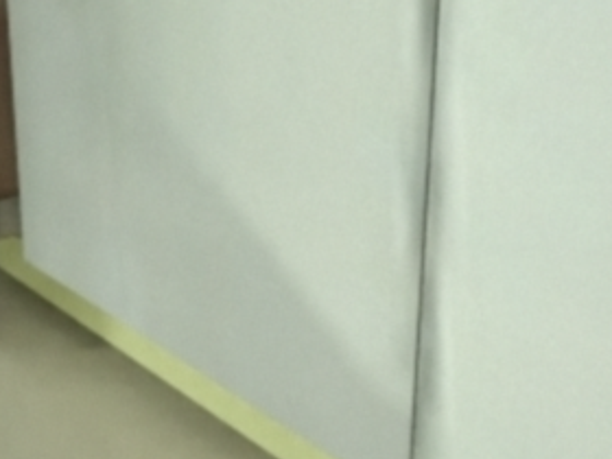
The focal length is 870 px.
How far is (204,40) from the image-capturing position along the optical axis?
53.7 cm

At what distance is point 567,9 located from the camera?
1.156 feet

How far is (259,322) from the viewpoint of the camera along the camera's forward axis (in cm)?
56.3

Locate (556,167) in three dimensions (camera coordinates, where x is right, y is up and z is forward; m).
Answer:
(0.108, 0.027, 0.375)

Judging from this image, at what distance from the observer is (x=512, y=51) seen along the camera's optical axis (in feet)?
1.235

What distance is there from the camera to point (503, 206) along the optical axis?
40.1 cm

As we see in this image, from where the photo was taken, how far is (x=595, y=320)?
0.381 meters

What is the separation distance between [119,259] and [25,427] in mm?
192

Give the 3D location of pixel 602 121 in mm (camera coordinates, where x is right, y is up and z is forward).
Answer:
(122, 45, 354)

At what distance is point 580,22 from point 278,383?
30.8 cm

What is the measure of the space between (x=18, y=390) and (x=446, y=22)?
22.92 inches

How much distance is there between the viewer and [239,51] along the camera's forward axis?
51.4cm

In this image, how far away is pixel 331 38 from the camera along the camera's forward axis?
457 mm

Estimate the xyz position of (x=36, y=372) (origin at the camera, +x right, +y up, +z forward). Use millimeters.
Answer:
(-256, -134, 842)

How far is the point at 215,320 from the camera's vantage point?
598 millimetres
